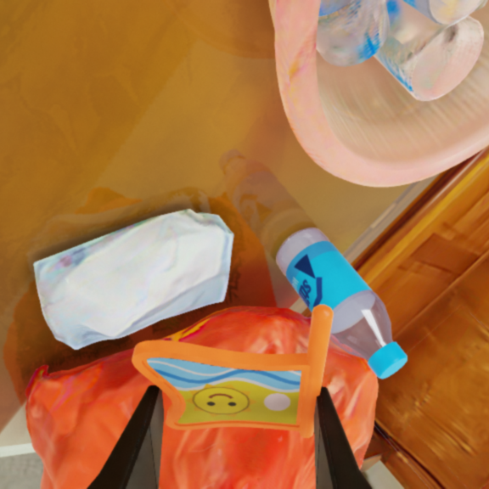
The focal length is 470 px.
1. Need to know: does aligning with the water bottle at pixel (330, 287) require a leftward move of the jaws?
no
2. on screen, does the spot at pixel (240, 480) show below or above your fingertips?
below
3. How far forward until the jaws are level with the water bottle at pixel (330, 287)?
26.7cm
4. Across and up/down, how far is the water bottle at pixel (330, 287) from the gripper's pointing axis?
right: 6.6cm / down: 11.0cm
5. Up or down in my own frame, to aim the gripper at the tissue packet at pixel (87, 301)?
down
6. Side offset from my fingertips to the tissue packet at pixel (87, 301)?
left: 11.8cm
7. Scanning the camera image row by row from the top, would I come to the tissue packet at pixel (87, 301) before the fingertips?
yes
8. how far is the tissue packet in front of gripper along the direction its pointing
18.4cm
